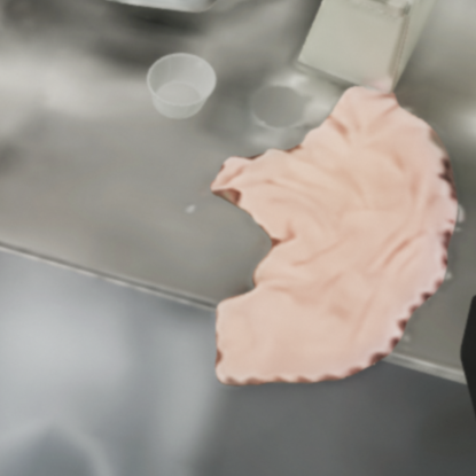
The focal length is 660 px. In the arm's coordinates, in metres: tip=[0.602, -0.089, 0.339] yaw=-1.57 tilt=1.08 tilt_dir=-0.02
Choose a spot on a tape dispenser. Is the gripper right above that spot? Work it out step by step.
Tape dispenser: pixel (357, 44)
Where the gripper would land: below the image
Offset right in the image ≈ 0.119 m
Offset up in the image ≈ 0.321 m
Image right, in the arm's axes = (cos(yaw), sin(yaw)) = (cos(-1.57), sin(-1.57)) = (0.001, -1.000)
Image up, in the arm's axes = (-sin(yaw), cos(yaw)) = (1.000, 0.001)
Move = offset right × image right + offset up × image up = 0.119 × (0.001, -1.000) + 0.321 × (1.000, 0.001) = (0.321, -0.119) m
New position = tip + move = (0.602, -0.089) + (0.321, -0.119) = (0.923, -0.208) m
Length of the move = √(0.321² + (-0.119)²) = 0.342 m
Lined up (within 0.02 m)? 0.342 ≥ 0.02, so no
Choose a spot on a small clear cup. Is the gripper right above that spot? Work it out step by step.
Small clear cup: pixel (174, 87)
Where the gripper would land: below the image
Offset right in the image ≈ -0.020 m
Offset up in the image ≈ 0.306 m
Image right, in the arm's axes = (cos(yaw), sin(yaw)) = (cos(-1.57), sin(-1.57)) = (0.001, -1.000)
Image up, in the arm's axes = (-sin(yaw), cos(yaw)) = (1.000, 0.001)
Move = offset right × image right + offset up × image up = -0.020 × (0.001, -1.000) + 0.306 × (1.000, 0.001) = (0.306, 0.020) m
New position = tip + move = (0.602, -0.089) + (0.306, 0.020) = (0.908, -0.069) m
Length of the move = √(0.306² + 0.020²) = 0.307 m
Lined up (within 0.02 m)? 0.307 ≥ 0.02, so no
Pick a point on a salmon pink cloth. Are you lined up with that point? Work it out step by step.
Salmon pink cloth: pixel (340, 223)
Where the gripper would land: below the image
Offset right in the image ≈ 0.098 m
Offset up in the image ≈ 0.183 m
Image right, in the arm's axes = (cos(yaw), sin(yaw)) = (cos(-1.57), sin(-1.57)) = (0.001, -1.000)
Image up, in the arm's axes = (-sin(yaw), cos(yaw)) = (1.000, 0.001)
Move = offset right × image right + offset up × image up = 0.098 × (0.001, -1.000) + 0.183 × (1.000, 0.001) = (0.183, -0.098) m
New position = tip + move = (0.602, -0.089) + (0.183, -0.098) = (0.785, -0.187) m
Length of the move = √(0.183² + (-0.098)²) = 0.208 m
Lined up (within 0.02 m)? 0.208 ≥ 0.02, so no
